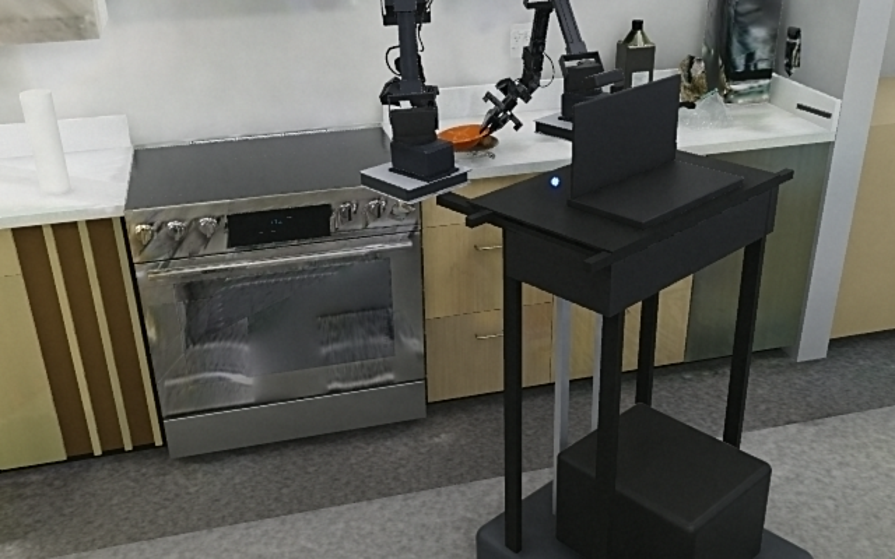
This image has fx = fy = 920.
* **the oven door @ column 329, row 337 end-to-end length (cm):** 80
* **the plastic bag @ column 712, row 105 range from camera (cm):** 305
